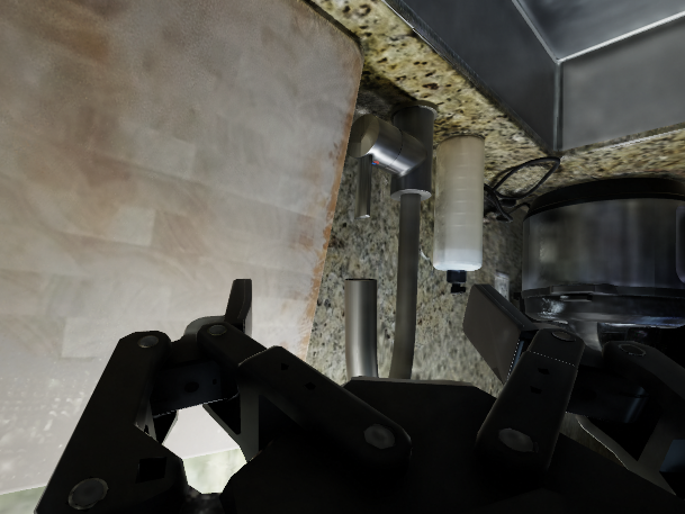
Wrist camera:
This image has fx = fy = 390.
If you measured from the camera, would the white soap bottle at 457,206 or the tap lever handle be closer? The tap lever handle.
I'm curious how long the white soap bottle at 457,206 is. I'd put the white soap bottle at 457,206 at 0.178 metres.
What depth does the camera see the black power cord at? 0.734 metres, roughly.
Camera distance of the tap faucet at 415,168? Its depth is about 0.448 metres.
